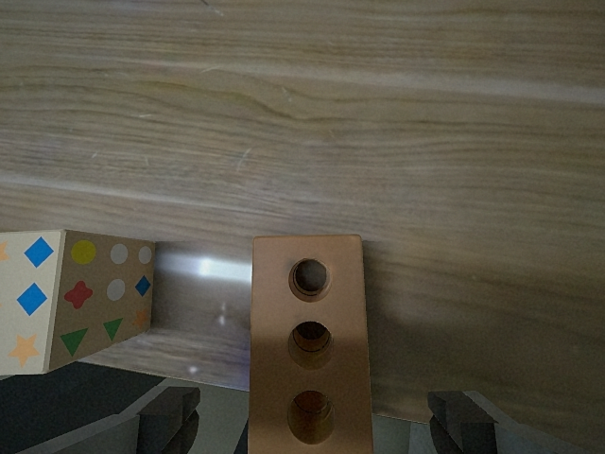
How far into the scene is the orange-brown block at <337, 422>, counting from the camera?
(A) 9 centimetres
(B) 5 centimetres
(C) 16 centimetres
(A) 9 centimetres
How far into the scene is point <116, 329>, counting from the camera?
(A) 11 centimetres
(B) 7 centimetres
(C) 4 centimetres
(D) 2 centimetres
(A) 11 centimetres
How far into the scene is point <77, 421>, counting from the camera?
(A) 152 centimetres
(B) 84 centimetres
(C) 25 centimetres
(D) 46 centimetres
(D) 46 centimetres
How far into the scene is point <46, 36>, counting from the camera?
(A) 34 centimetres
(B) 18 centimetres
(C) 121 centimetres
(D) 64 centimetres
(B) 18 centimetres
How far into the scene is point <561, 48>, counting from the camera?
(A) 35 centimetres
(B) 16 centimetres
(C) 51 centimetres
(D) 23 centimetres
(B) 16 centimetres
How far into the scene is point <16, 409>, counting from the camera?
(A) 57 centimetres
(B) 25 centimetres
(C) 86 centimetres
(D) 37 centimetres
(D) 37 centimetres
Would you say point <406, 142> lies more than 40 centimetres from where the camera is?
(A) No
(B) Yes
(A) No
